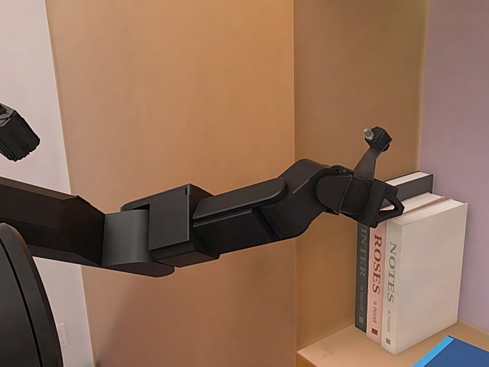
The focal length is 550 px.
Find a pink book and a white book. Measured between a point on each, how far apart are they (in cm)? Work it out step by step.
Pink book: at (374, 267), depth ≈ 91.9 cm
White book: at (436, 255), depth ≈ 91.8 cm
Difference across the image ≈ 10.6 cm
Depth difference = 91.9 - 91.8 = 0.1 cm
Distance = sqrt(difference across the image^2 + depth difference^2) = sqrt(10.6^2 + 0.1^2) = 10.6 cm
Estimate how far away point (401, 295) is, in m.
0.89
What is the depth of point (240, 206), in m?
0.74
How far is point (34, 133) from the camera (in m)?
0.50
